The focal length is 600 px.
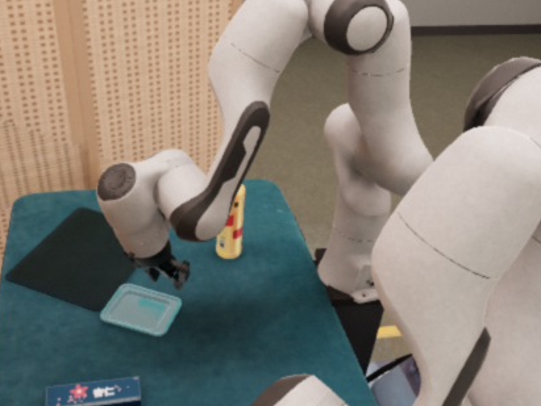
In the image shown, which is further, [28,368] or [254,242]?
[254,242]

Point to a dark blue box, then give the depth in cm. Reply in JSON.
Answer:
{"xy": [113, 401], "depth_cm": 104.3}

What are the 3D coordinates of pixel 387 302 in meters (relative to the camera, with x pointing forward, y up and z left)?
(0.550, -0.090, -0.105)

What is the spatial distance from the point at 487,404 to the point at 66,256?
3.218 ft

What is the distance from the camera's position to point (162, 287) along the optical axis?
1.318 meters

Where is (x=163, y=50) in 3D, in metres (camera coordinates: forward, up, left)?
(1.627, 0.414, 0.290)

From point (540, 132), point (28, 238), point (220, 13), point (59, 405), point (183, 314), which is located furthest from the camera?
point (220, 13)

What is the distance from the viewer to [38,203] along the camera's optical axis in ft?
5.002

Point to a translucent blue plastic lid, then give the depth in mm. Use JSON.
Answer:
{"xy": [124, 304], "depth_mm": 1263}

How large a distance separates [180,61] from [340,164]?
2.234 feet

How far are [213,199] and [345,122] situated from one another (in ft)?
1.209

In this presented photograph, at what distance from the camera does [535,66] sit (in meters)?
0.583

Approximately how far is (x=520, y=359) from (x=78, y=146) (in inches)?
50.39

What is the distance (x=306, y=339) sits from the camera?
4.044 ft

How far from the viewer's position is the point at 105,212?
96.9 cm

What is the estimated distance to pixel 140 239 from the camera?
1026 millimetres

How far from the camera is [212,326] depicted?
1238 mm

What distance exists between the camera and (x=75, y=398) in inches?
40.92

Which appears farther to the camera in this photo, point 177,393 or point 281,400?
point 177,393
